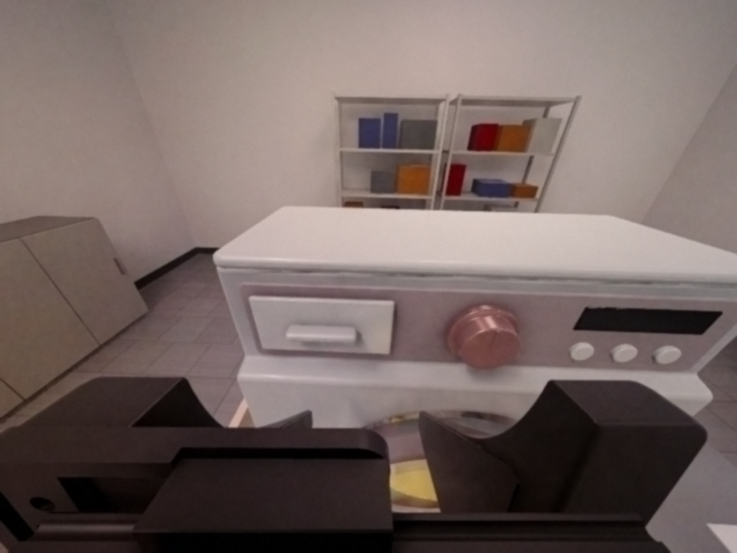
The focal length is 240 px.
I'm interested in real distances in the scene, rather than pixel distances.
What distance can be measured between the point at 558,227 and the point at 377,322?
0.20 m

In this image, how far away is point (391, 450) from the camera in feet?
0.65

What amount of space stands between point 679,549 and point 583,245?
0.76 m

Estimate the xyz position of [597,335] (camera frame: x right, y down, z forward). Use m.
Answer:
(0.167, 0.043, 0.172)

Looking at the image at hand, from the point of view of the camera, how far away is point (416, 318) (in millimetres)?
170

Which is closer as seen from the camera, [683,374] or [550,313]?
[550,313]

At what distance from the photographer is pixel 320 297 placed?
6.43 inches

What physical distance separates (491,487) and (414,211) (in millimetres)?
236

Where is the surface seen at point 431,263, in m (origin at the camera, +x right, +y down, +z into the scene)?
(0.040, -0.008, 0.150)

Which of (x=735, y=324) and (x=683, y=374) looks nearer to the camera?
(x=735, y=324)

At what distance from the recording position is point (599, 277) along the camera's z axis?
15.0 cm

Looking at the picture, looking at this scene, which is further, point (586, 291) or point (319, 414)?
point (319, 414)

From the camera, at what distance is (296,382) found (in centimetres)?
18.7

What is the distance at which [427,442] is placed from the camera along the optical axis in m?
0.12

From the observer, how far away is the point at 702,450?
23.95 inches

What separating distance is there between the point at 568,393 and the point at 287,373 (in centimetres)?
18.7

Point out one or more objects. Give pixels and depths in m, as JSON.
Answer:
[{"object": "washing machine dial", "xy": [489, 333], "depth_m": 0.150}, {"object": "washing machine soap drawer", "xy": [274, 317], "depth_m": 0.168}]

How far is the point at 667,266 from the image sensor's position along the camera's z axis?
15.1cm
